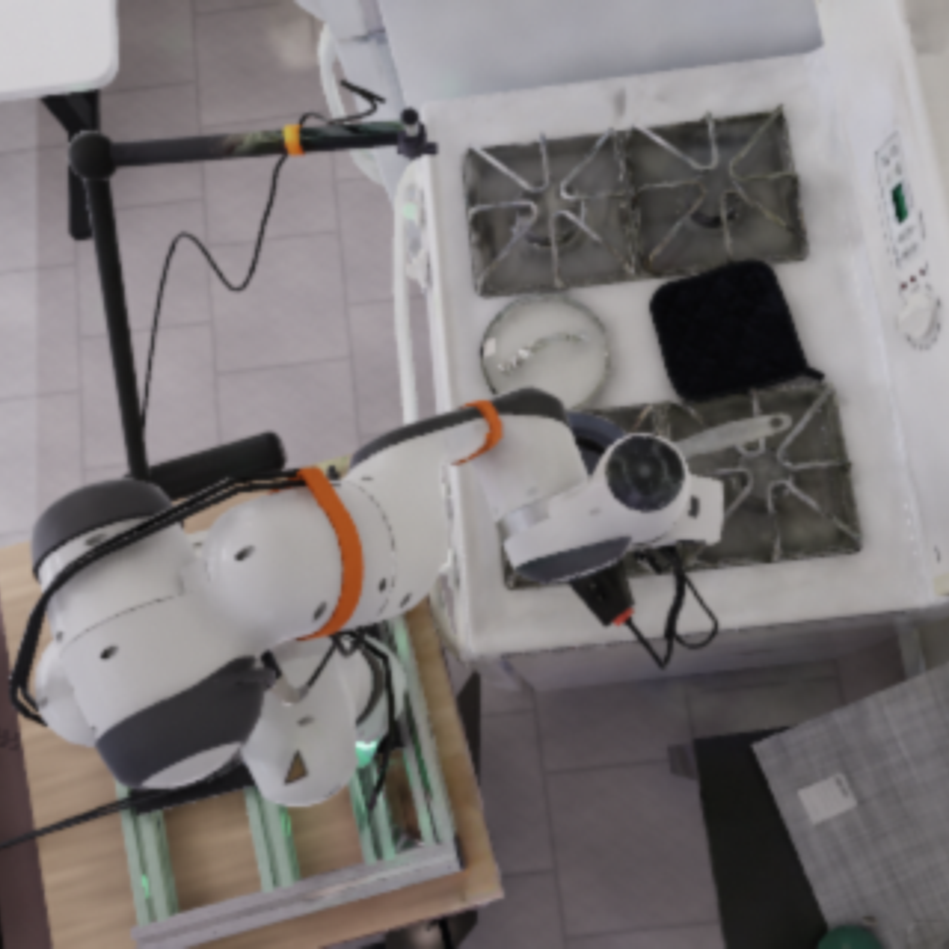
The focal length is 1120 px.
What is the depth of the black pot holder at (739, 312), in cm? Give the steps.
Actual span ~ 17.3 cm
Opposite edges: (661, 352), (791, 318)
Span in pixels = sqrt((791 - 661)**2 + (352 - 318)**2) = 134 px
Distance = focal length * actual span / span in pixels = 1120 * 17.3 / 134 = 144.6 cm
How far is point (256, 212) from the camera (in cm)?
253.4
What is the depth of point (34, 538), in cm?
76.2
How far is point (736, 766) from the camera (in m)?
1.470
